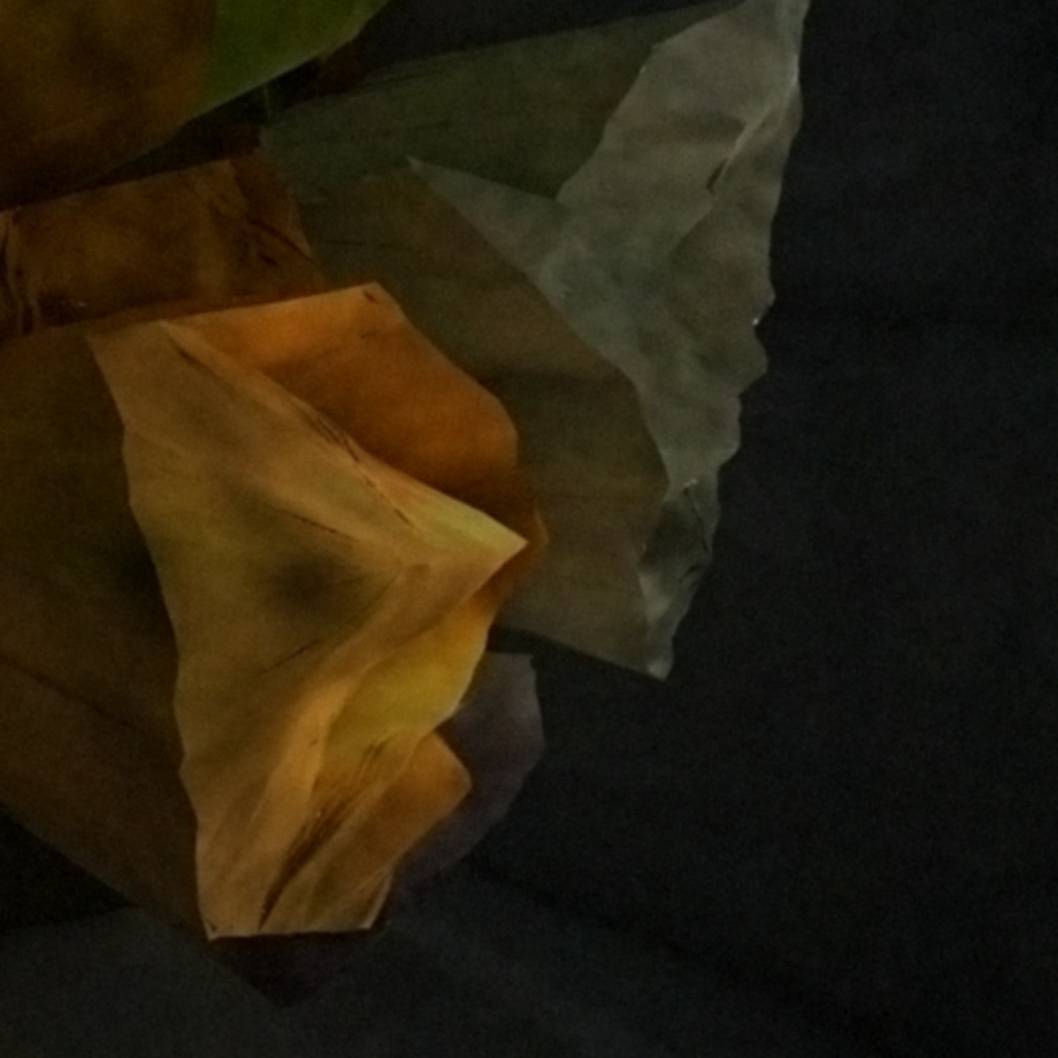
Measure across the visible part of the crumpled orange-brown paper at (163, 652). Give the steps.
Real span ≈ 6.0 cm
Opposite edges: (113, 313), (206, 940)
Apparent span = √((206 - 113)² + (940 - 313)²) = 634 px
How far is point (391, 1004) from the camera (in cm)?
21.2
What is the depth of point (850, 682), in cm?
29.5
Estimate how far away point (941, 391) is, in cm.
30.3
